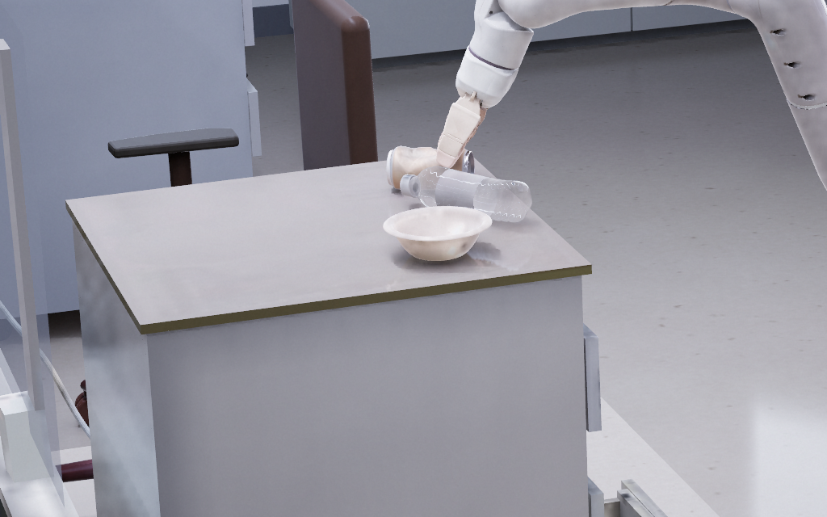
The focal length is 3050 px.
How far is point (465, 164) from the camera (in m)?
4.460
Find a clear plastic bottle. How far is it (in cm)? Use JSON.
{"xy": [475, 195], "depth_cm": 432.1}
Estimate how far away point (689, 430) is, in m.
5.906
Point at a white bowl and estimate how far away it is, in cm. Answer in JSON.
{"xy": [456, 232], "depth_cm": 424.8}
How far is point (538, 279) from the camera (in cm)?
412.5
